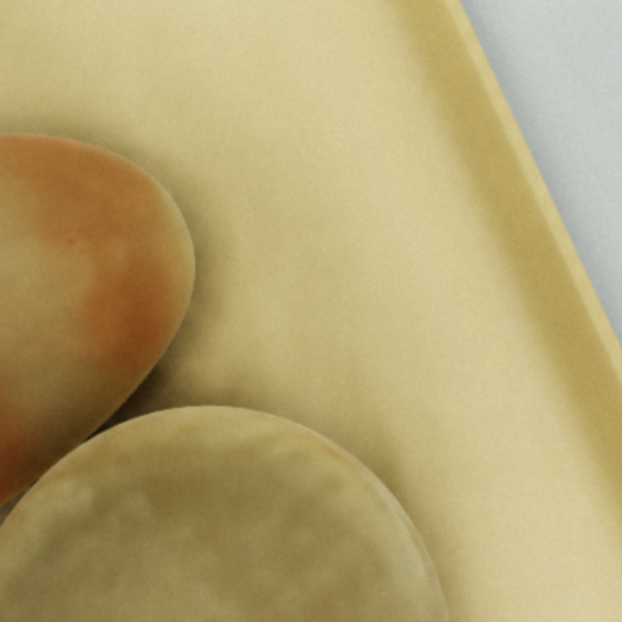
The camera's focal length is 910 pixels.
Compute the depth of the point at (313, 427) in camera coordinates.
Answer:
About 14.6 centimetres
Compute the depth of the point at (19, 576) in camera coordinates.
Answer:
About 10.4 centimetres
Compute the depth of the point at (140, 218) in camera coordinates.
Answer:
About 13.1 centimetres
